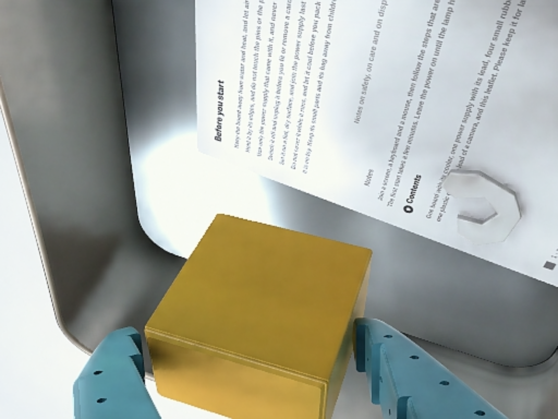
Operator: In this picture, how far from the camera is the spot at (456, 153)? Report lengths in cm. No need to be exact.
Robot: about 19 cm
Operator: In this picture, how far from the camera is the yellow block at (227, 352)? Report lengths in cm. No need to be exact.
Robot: about 13 cm
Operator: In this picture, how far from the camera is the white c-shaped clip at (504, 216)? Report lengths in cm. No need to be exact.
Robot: about 20 cm
